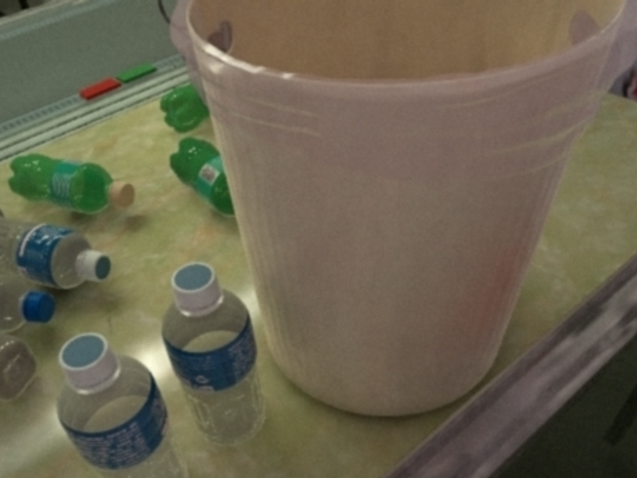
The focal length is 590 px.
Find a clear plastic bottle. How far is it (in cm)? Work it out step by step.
Location: (122, 435)
Edge pixels: (84, 461), (168, 419)
Size in pixels = √((168 − 84)² + (461 − 419)²) = 94 px
Physical size ≈ 5.9 cm
Depth = focal length × physical size / size in pixels = 590 × 5.9 / 94 = 37.0 cm
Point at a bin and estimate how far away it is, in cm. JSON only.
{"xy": [362, 253], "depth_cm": 35.3}
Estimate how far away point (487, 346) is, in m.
0.458
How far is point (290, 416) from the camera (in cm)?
50.1
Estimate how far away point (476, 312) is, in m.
0.407
